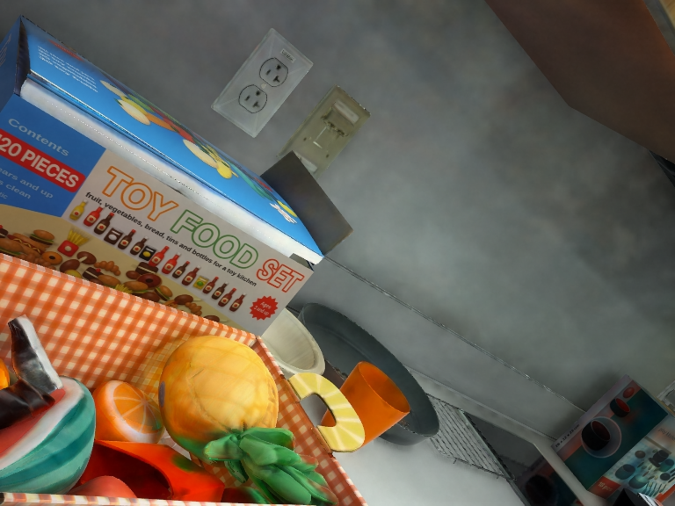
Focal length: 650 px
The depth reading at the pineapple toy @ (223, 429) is 0.437 meters.
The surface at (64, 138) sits 0.447 meters from the camera.
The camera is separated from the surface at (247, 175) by 0.635 meters.
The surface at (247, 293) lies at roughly 0.572 meters from the camera.
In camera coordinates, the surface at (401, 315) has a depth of 1.081 meters.
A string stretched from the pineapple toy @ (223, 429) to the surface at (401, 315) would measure 0.669 meters.
